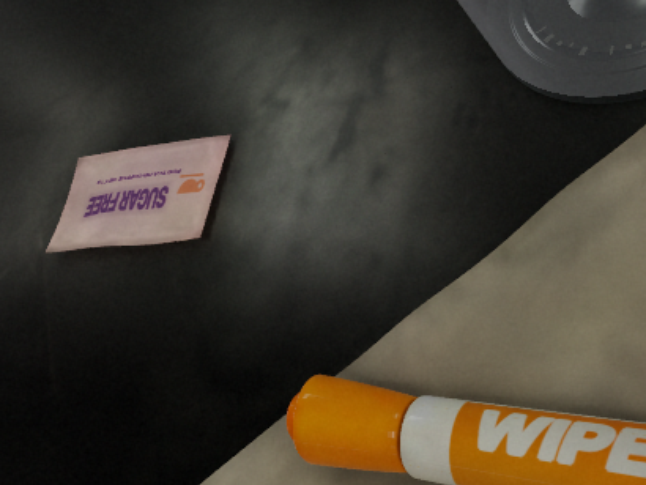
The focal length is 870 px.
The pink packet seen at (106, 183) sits 27 centimetres from the camera.
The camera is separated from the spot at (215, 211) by 25 centimetres.
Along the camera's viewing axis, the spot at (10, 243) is 29 centimetres out.
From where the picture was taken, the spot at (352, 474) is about 19 centimetres away.
